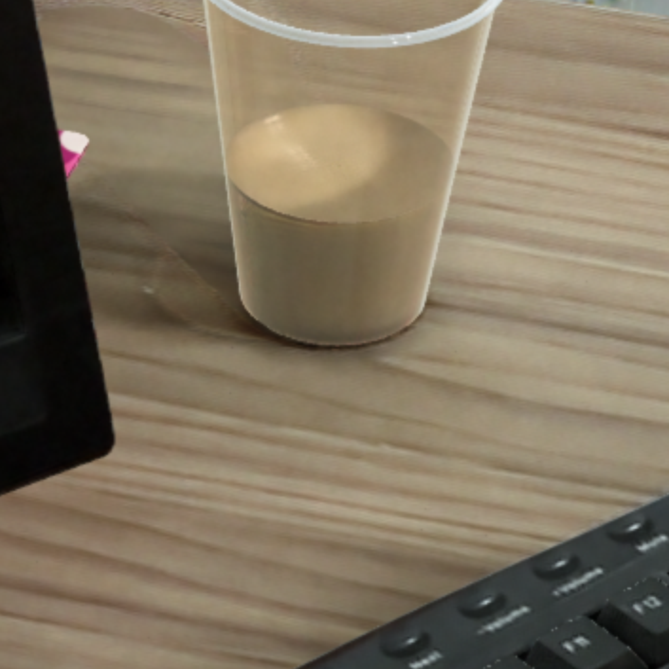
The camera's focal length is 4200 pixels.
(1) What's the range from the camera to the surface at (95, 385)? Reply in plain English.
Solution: The camera depth at the surface at (95, 385) is 78.3 centimetres.
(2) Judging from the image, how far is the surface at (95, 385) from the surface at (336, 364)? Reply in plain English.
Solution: A string stretched from the surface at (95, 385) to the surface at (336, 364) would measure 17.4 centimetres.
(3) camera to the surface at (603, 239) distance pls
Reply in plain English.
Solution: Looking through the camera, the surface at (603, 239) is about 100.0 centimetres away.
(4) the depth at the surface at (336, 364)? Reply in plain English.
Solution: The distance from the camera to the surface at (336, 364) comes out to 95.2 centimetres.
